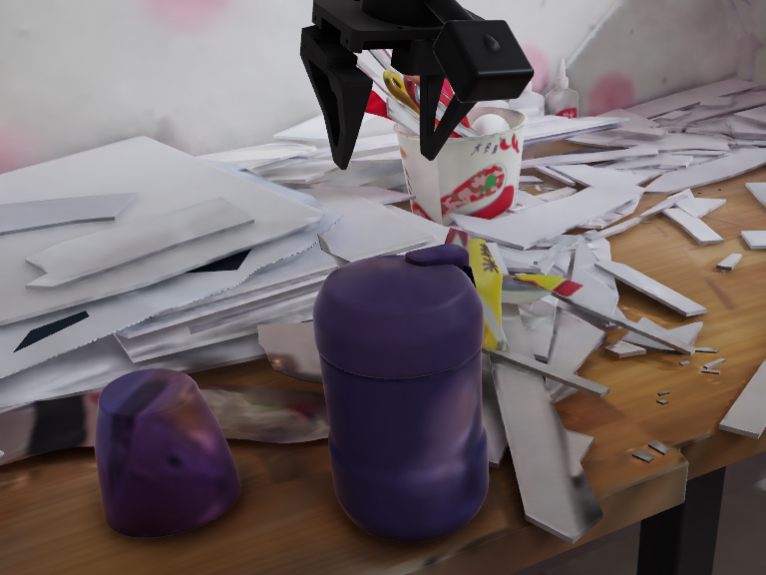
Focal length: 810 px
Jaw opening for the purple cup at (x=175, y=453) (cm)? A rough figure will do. 6 centimetres
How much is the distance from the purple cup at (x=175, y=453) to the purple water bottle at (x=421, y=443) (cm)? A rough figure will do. 11 centimetres
